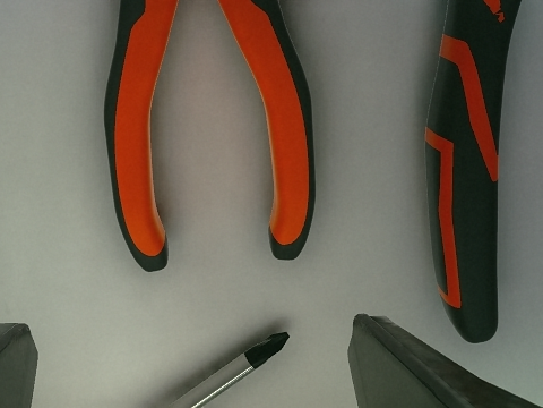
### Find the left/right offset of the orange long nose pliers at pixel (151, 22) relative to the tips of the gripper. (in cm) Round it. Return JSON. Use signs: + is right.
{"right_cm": -1}

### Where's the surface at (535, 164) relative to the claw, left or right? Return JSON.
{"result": "right"}

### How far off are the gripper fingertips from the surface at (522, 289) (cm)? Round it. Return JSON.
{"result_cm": 13}

